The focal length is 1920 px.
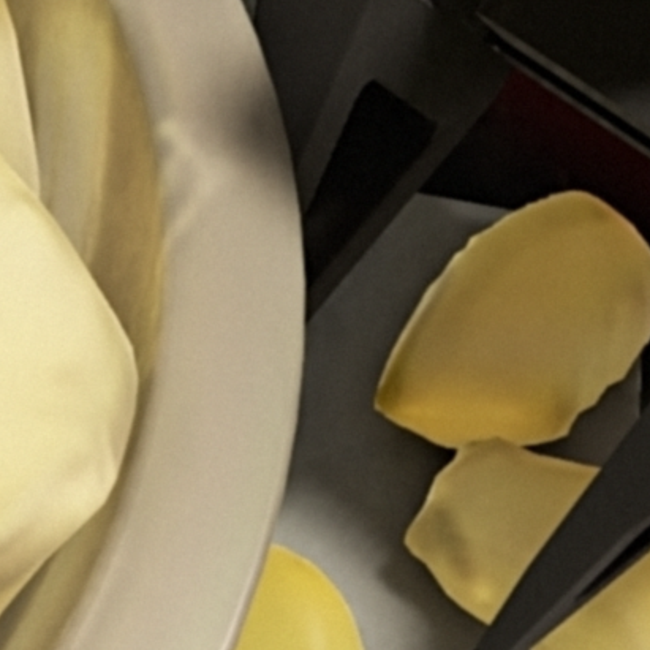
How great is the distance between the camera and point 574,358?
358 mm

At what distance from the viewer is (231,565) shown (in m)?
0.21

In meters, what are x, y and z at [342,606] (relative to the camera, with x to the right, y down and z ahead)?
(0.003, 0.045, 0.309)

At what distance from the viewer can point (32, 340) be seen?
214 millimetres

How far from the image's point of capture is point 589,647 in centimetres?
31.9

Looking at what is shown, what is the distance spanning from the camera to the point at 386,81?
0.945ft

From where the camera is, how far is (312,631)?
304 millimetres

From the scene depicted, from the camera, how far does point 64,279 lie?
0.720 feet

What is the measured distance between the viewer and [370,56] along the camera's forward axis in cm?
27.9

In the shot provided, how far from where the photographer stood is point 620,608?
31.9 cm
